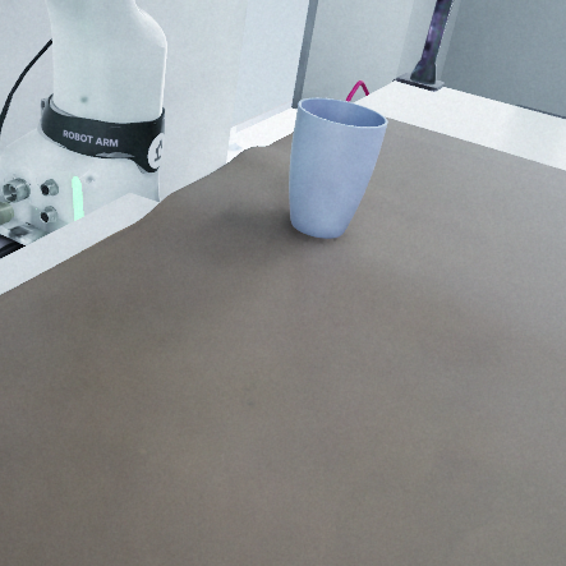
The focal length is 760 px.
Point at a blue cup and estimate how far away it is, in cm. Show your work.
Location: (341, 174)
Endpoints: (321, 237), (344, 101)
Apparent size = sqrt((344 - 321)^2 + (237 - 101)^2) = 138 px
Actual size: about 12.5 cm
Distance from the camera = focal length * actual size / apparent size = 760 * 12.5 / 138 = 68.8 cm
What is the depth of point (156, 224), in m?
0.667
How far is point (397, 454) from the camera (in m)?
0.456
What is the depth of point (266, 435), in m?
0.451
